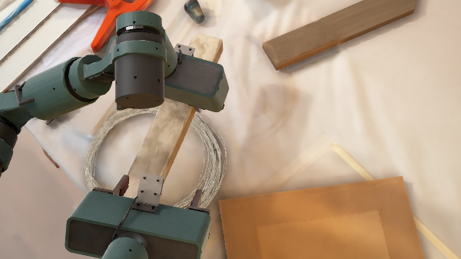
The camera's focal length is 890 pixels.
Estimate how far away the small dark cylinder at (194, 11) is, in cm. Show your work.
Actual span: about 4.1 cm
Edges: (188, 0), (200, 23)
Apparent span = sqrt((200 - 188)^2 + (23 - 0)^2) = 26 px
Depth = focal length * actual span / apparent span = 890 * 4.1 / 26 = 140.3 cm
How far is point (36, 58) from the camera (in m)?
1.409
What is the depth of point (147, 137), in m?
1.220
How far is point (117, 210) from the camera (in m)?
1.024
